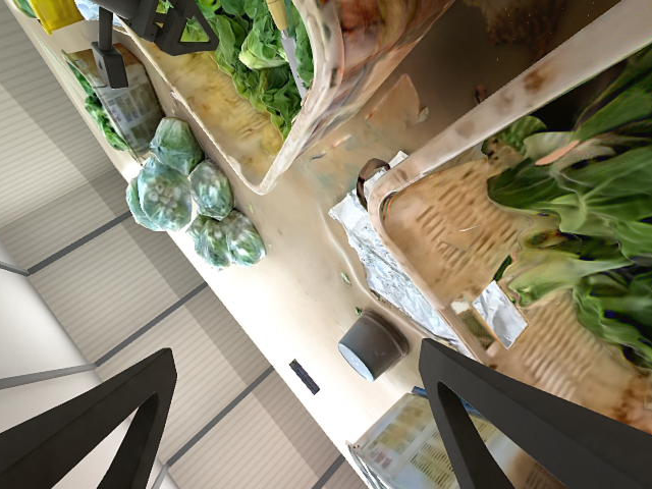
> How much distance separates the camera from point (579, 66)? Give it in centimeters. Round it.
17 centimeters, roughly.
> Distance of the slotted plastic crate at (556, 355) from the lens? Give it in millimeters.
Depth: 450 millimeters.
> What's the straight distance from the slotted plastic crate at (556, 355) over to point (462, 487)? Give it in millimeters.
About 458 millimeters, straight-line.
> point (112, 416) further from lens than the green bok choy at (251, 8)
no
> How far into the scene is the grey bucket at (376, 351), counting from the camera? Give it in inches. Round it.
Roughly 55 inches from the viewpoint.
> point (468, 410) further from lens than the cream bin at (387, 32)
yes
